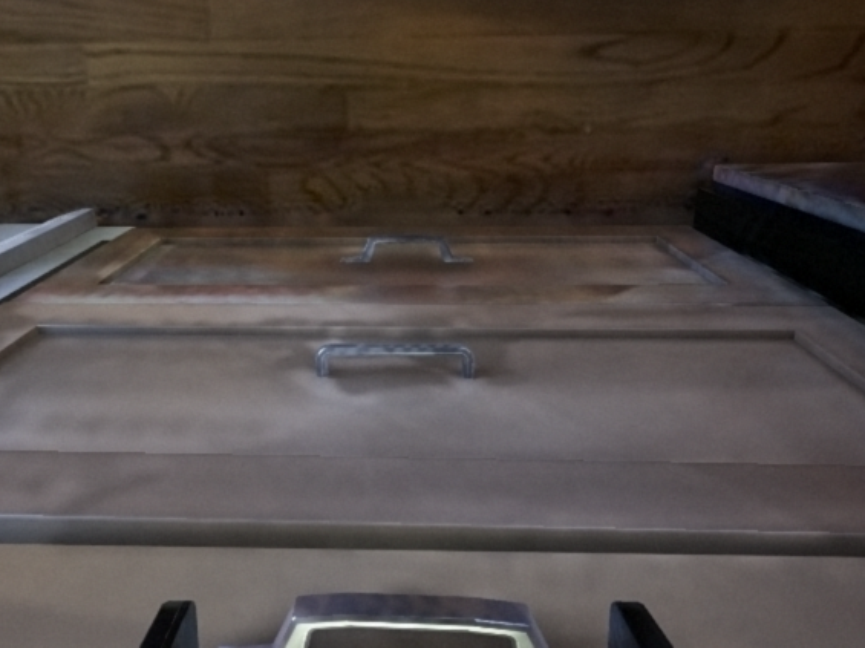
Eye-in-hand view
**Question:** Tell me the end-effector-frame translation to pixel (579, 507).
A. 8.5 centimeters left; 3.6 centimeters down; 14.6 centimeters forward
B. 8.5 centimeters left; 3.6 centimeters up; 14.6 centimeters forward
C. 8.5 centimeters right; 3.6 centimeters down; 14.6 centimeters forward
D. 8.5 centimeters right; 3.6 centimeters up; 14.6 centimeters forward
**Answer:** C

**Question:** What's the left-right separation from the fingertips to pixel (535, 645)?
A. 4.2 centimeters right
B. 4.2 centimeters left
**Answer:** A

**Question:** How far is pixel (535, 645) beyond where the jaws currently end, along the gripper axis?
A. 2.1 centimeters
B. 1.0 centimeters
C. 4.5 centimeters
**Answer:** C

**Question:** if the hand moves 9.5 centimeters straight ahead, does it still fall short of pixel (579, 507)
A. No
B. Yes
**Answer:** B

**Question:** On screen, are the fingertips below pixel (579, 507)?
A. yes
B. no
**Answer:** A

